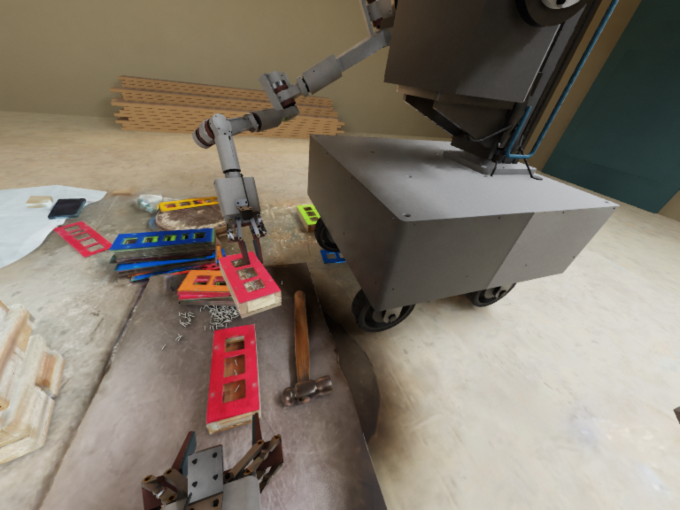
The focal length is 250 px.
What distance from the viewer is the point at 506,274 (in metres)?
0.555

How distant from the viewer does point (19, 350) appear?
40.4 centimetres

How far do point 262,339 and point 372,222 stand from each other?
369 mm

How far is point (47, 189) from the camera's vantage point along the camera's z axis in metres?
1.086

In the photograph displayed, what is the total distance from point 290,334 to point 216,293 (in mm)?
208

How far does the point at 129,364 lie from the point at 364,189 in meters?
0.573

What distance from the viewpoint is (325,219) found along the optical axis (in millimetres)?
705

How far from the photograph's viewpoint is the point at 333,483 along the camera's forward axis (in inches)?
15.23

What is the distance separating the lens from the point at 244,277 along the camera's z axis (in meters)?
0.581

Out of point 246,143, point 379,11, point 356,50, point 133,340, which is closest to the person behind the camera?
point 133,340

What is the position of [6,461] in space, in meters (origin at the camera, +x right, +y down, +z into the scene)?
(-0.528, 0.328, 0.395)

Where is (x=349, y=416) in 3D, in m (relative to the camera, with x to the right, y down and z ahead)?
(0.017, 0.302, 0.466)

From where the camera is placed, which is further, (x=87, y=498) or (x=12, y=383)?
(x=12, y=383)

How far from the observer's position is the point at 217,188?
548mm

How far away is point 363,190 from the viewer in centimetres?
46.1

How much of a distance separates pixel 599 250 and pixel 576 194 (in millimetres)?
1011

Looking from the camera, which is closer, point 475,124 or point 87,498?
point 87,498
